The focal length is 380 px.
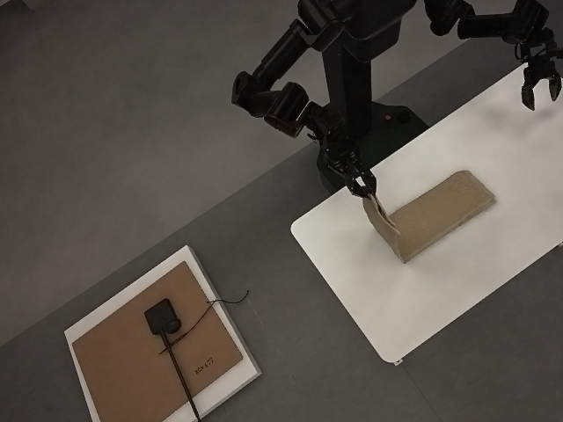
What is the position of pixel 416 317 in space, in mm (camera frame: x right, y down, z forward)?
(436, 345, 1224)

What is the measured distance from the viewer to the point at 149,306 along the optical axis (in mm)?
2190

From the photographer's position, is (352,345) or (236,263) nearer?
(352,345)

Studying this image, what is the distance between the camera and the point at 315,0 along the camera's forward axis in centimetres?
110.5

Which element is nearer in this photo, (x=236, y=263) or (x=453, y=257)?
(x=453, y=257)

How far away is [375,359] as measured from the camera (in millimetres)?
1917

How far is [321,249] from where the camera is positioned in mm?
1393

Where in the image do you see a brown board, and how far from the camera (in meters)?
[129, 371], 2.059 meters

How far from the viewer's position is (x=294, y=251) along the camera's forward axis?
2.244 metres

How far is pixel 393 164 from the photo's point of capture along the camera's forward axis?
1469mm

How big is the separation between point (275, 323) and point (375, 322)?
0.952 m

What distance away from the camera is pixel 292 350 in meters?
2.021

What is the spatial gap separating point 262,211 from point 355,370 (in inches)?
41.75

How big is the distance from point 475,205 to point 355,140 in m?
0.891

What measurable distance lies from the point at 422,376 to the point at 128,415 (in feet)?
4.931

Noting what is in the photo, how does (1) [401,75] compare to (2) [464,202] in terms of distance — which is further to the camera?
(1) [401,75]

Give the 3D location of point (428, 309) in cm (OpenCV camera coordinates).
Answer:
(47.6, 31.7, 122.6)

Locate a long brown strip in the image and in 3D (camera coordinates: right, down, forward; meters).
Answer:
(445, 214), at (0.577, 0.011, 1.334)

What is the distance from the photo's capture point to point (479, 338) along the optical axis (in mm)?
1854

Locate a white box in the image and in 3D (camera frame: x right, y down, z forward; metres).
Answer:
(179, 255), at (-0.614, 0.268, 2.292)
